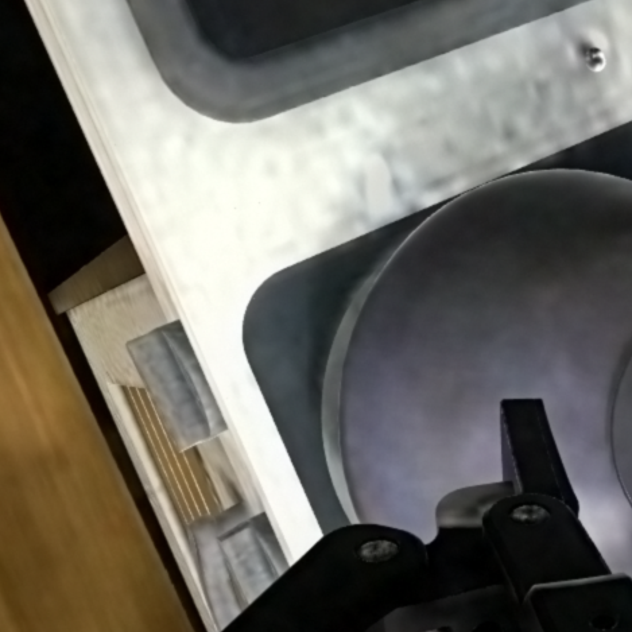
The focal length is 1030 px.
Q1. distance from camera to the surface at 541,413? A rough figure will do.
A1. About 16 cm.

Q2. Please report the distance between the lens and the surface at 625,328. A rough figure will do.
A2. About 22 cm.

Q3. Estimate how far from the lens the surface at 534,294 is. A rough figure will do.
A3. About 23 cm.

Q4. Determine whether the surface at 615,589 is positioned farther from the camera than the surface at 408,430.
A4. No.

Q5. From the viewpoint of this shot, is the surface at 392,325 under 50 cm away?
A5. Yes.

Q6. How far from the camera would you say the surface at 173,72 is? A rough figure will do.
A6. About 27 cm.

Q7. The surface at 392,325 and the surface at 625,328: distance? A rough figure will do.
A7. About 6 cm.

